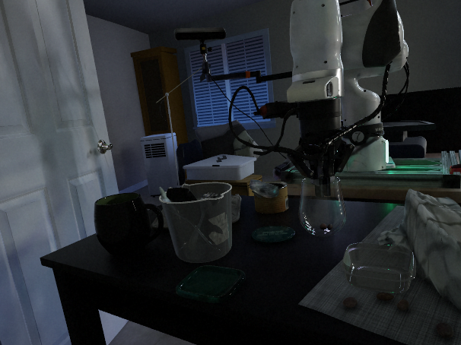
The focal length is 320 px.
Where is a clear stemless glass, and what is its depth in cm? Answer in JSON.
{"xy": [322, 219], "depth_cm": 58.7}
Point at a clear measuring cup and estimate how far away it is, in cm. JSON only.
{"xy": [201, 224], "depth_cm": 53.0}
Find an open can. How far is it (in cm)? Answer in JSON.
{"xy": [265, 201], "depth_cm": 77.6}
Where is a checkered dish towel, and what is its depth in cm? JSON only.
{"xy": [454, 241], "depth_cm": 39.8}
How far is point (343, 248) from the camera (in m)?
0.566
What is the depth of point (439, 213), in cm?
48.6
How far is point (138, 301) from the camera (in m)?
0.553
